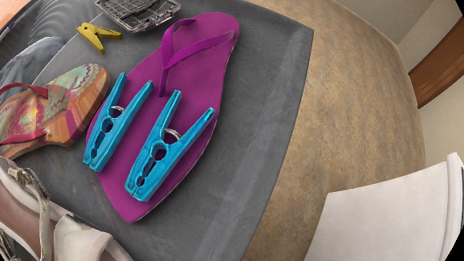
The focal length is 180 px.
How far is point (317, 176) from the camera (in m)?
1.17
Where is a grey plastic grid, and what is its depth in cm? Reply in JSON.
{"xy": [127, 7], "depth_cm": 19.7}
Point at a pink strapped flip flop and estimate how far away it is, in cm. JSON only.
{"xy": [86, 91], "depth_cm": 13.8}
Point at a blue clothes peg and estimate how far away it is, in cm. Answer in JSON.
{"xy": [144, 196], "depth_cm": 10.2}
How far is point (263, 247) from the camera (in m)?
0.93
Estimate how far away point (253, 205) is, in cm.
10.5
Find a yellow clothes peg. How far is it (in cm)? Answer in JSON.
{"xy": [86, 30], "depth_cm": 17.6}
